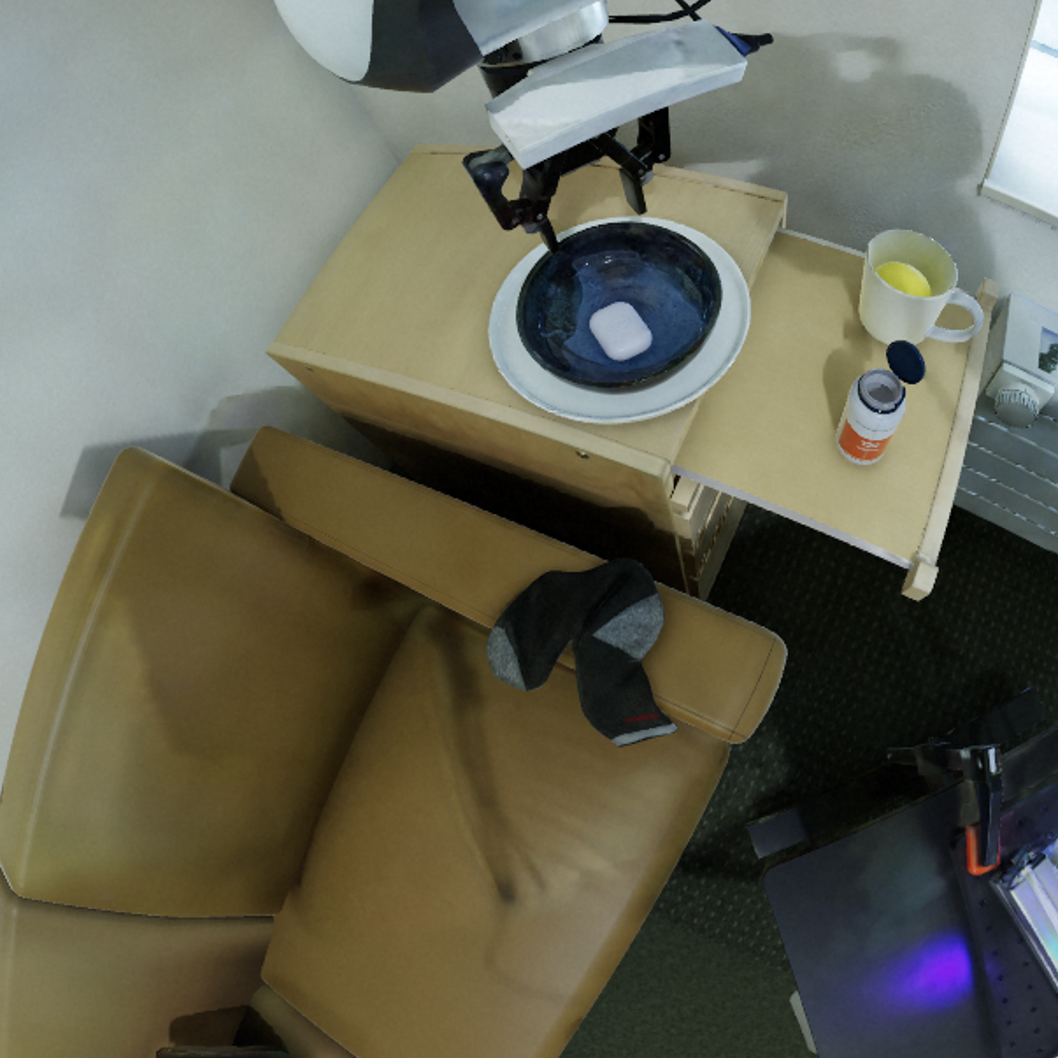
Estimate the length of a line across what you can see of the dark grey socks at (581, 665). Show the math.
Actual size ≈ 14.5 cm
Endpoints: (564, 572), (593, 727)
Size in the image = sqrt((593 - 564)^2 + (727 - 572)^2) = 158 px
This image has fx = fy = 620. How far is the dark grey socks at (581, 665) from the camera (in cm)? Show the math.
Depth = focal length * actual size / size in the image = 620 * 14.5 / 158 = 56.9 cm
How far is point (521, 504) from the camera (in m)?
0.925
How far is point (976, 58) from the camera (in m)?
0.352
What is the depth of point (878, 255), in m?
0.501
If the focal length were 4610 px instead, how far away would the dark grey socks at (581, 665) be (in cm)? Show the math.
Depth = focal length * actual size / size in the image = 4610 * 14.5 / 158 = 423.1 cm
